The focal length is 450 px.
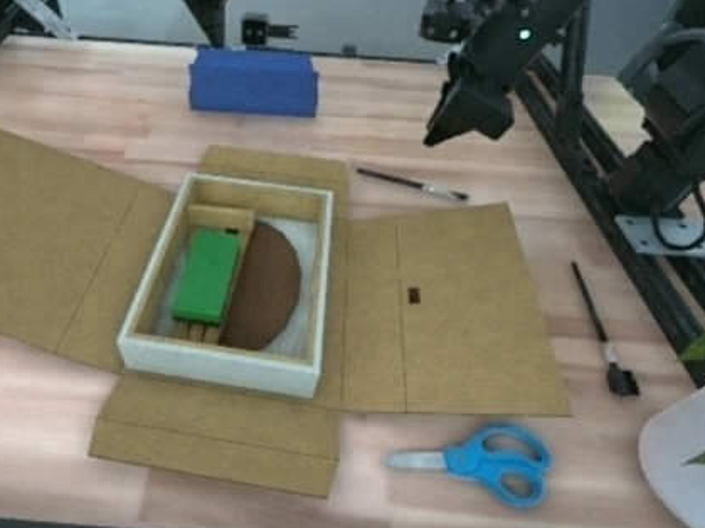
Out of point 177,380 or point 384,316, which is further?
point 384,316

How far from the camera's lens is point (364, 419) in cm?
36.2

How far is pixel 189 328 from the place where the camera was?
36.5 cm

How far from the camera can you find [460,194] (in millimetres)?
565

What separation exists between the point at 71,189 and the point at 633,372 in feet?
1.80

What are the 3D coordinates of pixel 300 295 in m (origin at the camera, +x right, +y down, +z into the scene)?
(-0.055, 0.029, 0.420)

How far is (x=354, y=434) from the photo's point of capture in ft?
1.16

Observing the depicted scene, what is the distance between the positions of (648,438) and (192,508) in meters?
0.33

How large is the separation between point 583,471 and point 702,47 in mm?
387

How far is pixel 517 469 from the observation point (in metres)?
0.36

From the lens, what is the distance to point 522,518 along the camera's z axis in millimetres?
344

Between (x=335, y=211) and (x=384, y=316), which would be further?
(x=335, y=211)

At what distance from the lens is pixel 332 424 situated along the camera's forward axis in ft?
1.13

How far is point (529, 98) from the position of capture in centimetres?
73.7

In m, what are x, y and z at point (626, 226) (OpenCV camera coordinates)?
(0.276, -0.040, 0.549)

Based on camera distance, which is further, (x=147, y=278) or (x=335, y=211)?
(x=335, y=211)

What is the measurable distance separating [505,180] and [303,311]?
339 mm

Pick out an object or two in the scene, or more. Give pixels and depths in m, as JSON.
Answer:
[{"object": "shallow rectangular box", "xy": [283, 211], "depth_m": 0.473}, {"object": "green box", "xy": [206, 288], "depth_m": 0.365}, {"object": "blue scissors", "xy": [478, 458], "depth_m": 0.354}, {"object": "brown wooden disc", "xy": [278, 259], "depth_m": 0.437}]
